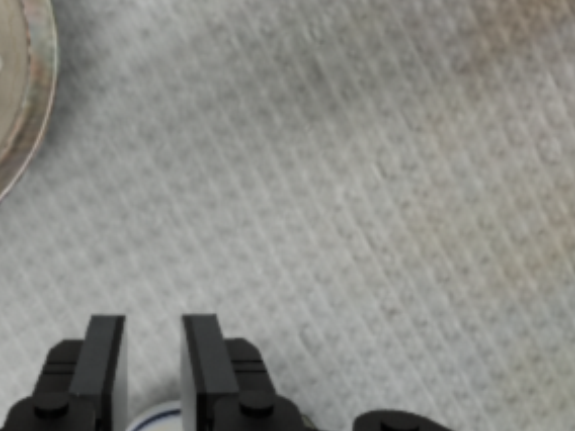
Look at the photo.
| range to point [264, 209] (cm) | 29.0 |
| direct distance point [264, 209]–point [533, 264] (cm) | 10.4 |
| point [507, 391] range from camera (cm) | 32.4 |
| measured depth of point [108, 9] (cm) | 26.4 |
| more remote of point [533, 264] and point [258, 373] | point [533, 264] |
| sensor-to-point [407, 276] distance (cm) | 30.6 |
